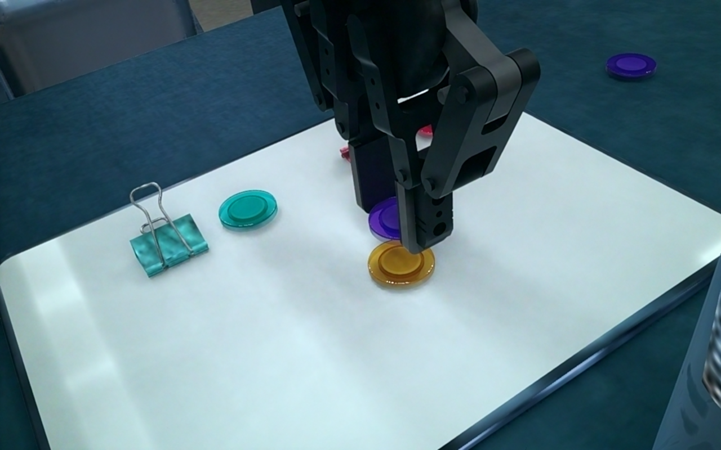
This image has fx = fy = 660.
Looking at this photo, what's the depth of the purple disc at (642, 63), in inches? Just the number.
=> 16.7
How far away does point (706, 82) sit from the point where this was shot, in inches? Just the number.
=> 16.1
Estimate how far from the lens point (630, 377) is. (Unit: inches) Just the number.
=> 10.0
